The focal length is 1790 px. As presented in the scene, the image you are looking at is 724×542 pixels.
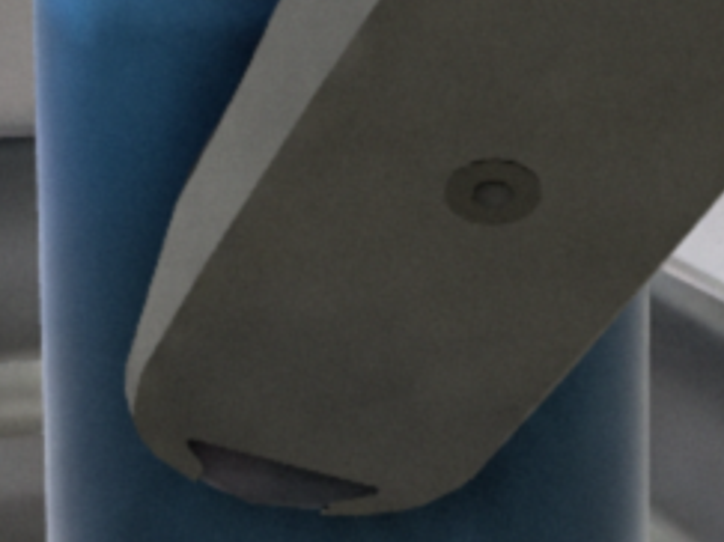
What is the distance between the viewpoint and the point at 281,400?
9.8 centimetres

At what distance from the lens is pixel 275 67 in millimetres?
87

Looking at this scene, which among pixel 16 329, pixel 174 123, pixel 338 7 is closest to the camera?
pixel 338 7

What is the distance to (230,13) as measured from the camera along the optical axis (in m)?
0.10

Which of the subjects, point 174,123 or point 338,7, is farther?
point 174,123

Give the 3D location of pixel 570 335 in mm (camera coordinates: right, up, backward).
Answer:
(11, -3, -92)

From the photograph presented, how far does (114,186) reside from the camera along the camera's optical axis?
107 millimetres

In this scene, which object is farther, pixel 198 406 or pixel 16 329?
pixel 16 329

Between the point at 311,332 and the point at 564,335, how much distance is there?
0.01 meters

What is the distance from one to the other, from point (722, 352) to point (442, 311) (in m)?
0.32

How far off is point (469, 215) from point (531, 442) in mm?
30

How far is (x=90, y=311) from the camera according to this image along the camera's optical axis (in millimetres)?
112

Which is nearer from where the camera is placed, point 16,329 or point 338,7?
point 338,7

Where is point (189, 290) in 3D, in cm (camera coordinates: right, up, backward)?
(-0.9, -0.1, -9.1)

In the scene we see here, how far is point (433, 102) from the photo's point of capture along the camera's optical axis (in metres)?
0.08

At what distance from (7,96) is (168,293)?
29.3cm

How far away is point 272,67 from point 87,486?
41 mm

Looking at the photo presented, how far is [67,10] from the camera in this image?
10.7 centimetres

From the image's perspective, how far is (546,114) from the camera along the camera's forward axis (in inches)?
3.14

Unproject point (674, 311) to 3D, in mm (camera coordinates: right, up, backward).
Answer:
(71, -9, -408)

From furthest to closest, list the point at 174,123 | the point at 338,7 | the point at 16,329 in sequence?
the point at 16,329 > the point at 174,123 > the point at 338,7

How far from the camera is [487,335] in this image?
93mm

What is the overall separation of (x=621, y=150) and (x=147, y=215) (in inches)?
1.37
